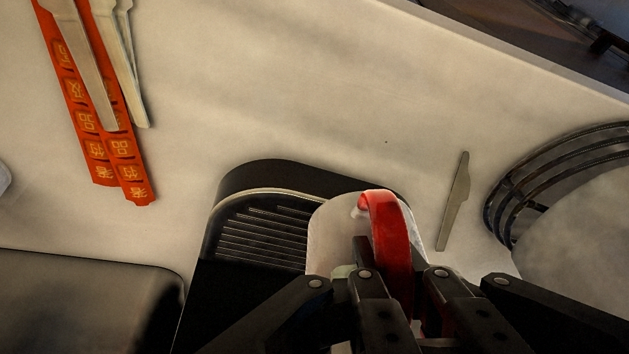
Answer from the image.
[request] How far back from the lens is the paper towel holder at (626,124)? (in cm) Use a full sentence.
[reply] From where the picture was taken, the paper towel holder at (626,124) is about 25.5 centimeters away.
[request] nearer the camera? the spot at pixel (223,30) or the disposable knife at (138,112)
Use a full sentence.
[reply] Between the spot at pixel (223,30) and the disposable knife at (138,112), the lens is nearest to the spot at pixel (223,30).
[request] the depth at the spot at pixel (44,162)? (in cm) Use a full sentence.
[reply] From the lens, the spot at pixel (44,162) is about 28.8 centimeters away.
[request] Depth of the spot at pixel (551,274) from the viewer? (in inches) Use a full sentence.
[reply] The estimated depth of the spot at pixel (551,274) from the camera is 9.9 inches.
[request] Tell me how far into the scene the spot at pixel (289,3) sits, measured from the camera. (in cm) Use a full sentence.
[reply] The distance from the camera to the spot at pixel (289,3) is 20.0 centimeters.
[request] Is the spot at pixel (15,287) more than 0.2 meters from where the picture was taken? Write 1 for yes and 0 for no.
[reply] 1
